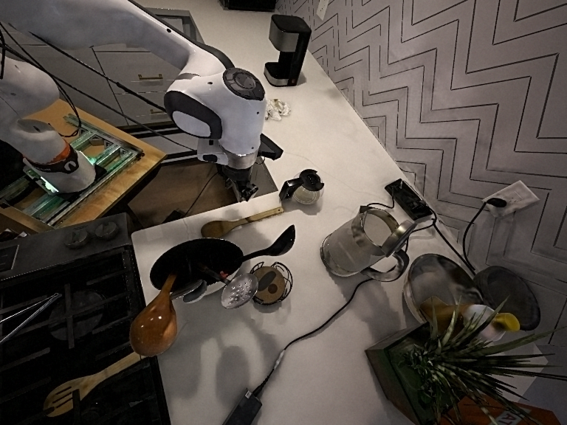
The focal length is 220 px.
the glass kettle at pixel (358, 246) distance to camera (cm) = 58
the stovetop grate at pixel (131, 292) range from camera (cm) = 57
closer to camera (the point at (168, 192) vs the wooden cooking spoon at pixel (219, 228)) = wooden cooking spoon at pixel (219, 228)
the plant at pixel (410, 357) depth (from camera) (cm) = 50
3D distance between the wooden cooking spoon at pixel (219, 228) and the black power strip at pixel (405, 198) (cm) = 78
